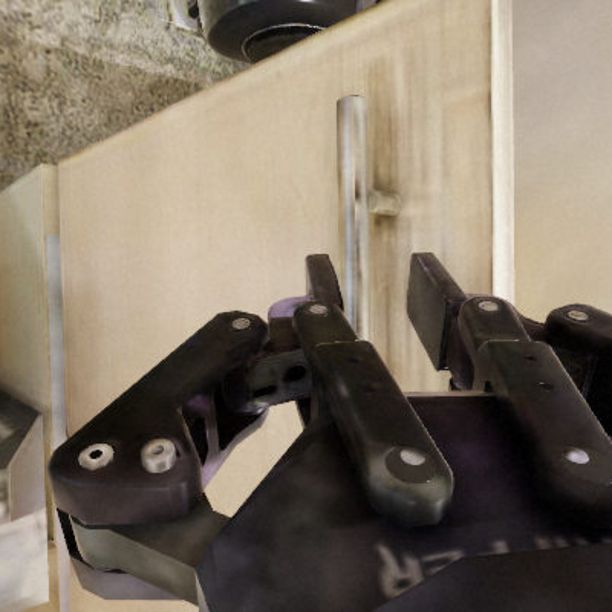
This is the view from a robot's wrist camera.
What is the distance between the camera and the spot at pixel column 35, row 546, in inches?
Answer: roughly 18.7 inches
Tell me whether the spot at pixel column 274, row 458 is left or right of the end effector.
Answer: left
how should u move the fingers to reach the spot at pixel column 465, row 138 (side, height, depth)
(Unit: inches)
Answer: right 1.7 inches, up 1.4 inches, forward 2.0 inches
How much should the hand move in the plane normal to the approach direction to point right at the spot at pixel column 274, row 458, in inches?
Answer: left 1.1 inches, down 5.2 inches
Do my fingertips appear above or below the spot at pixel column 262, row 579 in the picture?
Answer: above
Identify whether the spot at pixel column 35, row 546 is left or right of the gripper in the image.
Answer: left
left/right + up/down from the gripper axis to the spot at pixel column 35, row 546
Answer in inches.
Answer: left 9.3 inches, down 13.2 inches
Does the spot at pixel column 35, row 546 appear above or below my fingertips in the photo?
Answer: below
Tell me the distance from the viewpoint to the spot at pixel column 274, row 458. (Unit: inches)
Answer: roughly 11.3 inches
